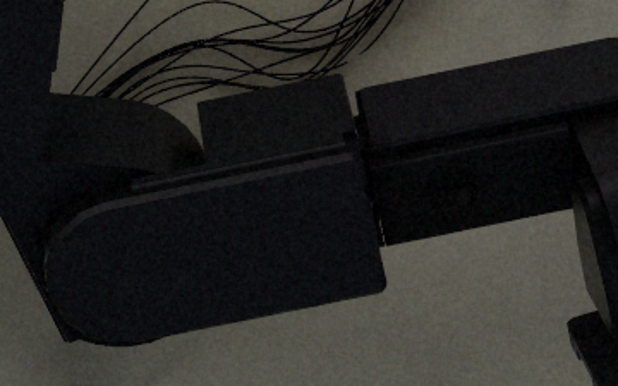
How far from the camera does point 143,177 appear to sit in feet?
5.892

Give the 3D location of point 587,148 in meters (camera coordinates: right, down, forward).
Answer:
(0.139, -0.022, 1.809)

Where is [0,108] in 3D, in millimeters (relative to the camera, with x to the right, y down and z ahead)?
(-150, -41, 1779)

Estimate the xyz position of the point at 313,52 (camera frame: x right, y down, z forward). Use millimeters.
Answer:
(2, -80, 2060)

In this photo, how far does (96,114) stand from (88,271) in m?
0.096

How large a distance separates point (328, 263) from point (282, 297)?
0.029 m

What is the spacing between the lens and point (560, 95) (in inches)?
71.62

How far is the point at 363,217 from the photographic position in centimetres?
179.9

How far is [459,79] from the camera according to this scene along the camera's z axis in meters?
1.835

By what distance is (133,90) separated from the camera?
2049mm

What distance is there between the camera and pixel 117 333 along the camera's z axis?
5.952 ft

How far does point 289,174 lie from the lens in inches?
70.27

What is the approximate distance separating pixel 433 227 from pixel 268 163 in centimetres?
11.0

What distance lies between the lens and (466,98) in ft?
5.991

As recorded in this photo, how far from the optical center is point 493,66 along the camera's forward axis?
1838 mm
